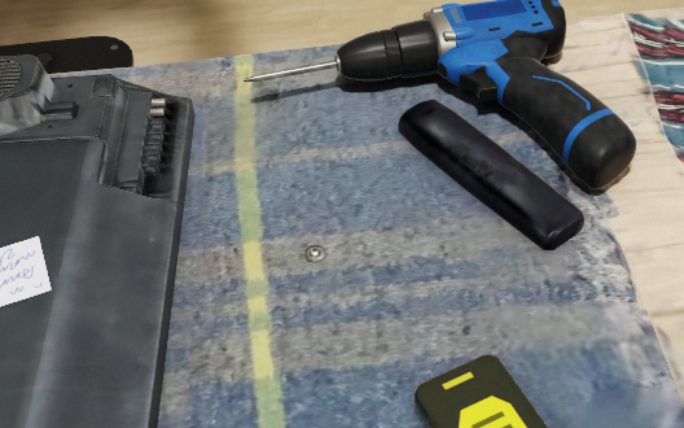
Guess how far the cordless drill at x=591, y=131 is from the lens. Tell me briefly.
The cordless drill at x=591, y=131 sits about 742 millimeters away.
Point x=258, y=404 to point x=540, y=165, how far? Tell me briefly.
It comes to 294 millimeters.
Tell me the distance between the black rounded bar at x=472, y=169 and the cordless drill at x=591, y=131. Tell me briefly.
Close to 92 millimeters.
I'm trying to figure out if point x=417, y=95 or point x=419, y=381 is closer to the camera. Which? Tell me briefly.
Should be point x=419, y=381.
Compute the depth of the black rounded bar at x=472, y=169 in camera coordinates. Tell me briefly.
764 millimeters or so.
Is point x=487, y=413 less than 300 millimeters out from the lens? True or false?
false
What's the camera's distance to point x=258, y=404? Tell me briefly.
About 659 millimeters from the camera.
